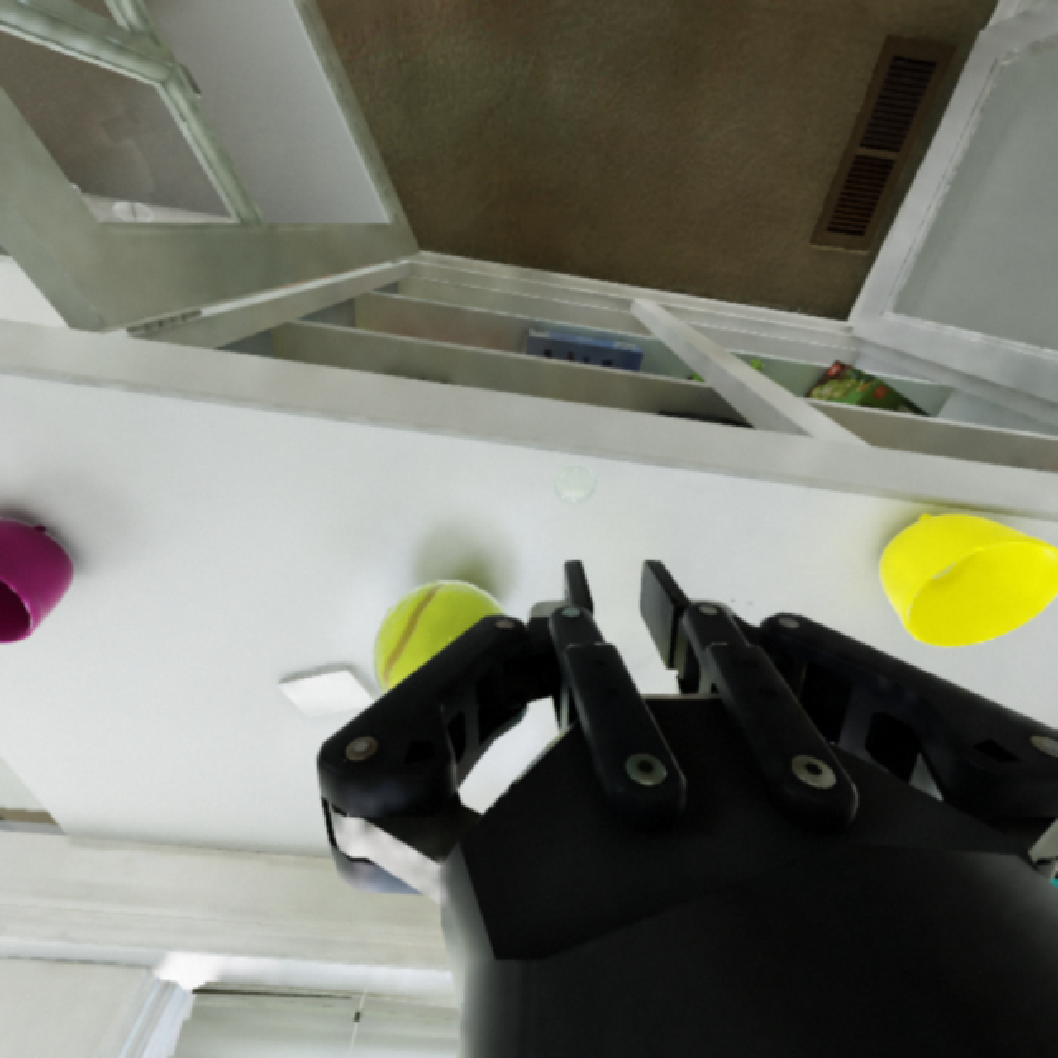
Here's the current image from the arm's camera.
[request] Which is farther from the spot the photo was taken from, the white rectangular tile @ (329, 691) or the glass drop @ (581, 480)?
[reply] The white rectangular tile is further away.
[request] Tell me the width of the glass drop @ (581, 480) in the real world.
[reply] roughly 0.7in
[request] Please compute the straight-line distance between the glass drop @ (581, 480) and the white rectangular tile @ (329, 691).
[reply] About 8.0in apart.
